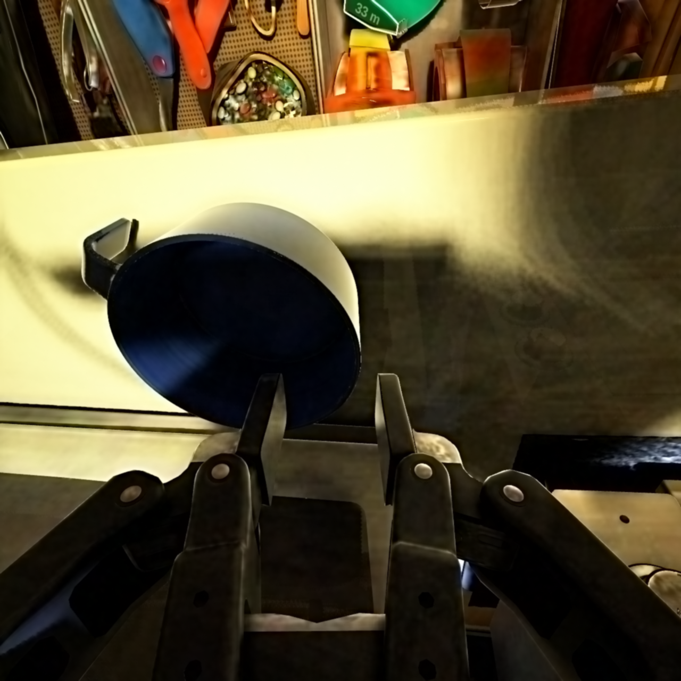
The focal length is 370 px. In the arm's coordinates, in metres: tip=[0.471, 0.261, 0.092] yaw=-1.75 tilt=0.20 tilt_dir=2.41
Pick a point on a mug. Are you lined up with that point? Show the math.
Mug: at (221, 334)
Spot straight below the gripper: (347, 289)
Gap right in the image ≈ -0.073 m
Gap up in the image ≈ -0.035 m
Image right, in the arm's axes = (cos(yaw), sin(yaw)) = (cos(-1.75), sin(-1.75)) = (-0.178, -0.984)
Image up, in the arm's axes = (-sin(yaw), cos(yaw)) = (0.984, -0.178)
Move = gap right × image right + gap up × image up = -0.073 × (-0.178, -0.984) + (-0.035) × (0.984, -0.178) = (-0.021, 0.078) m
Target = tip + move = (0.471, 0.261) + (-0.021, 0.078) = (0.450, 0.339) m
Distance to move = √((-0.021)² + 0.078²) = 0.081 m
Lined up (within 0.02 m)? 0.081 ≥ 0.02, so no
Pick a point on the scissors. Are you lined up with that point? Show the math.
Scissors: at (152, 24)
Spot straight below the gripper: (347, 289)
Gap right in the image ≈ -0.159 m
Gap up in the image ≈ 0.104 m
Image right, in the arm's axes = (cos(yaw), sin(yaw)) = (cos(-1.75), sin(-1.75)) = (-0.178, -0.984)
Image up, in the arm's axes = (-sin(yaw), cos(yaw)) = (0.984, -0.178)
Move = gap right × image right + gap up × image up = -0.159 × (-0.178, -0.984) + 0.104 × (0.984, -0.178) = (0.131, 0.138) m
Target = tip + move = (0.471, 0.261) + (0.131, 0.138) = (0.602, 0.399) m
Distance to move = √(0.131² + 0.138²) = 0.190 m
Lined up (within 0.02 m)? 0.190 ≥ 0.02, so no
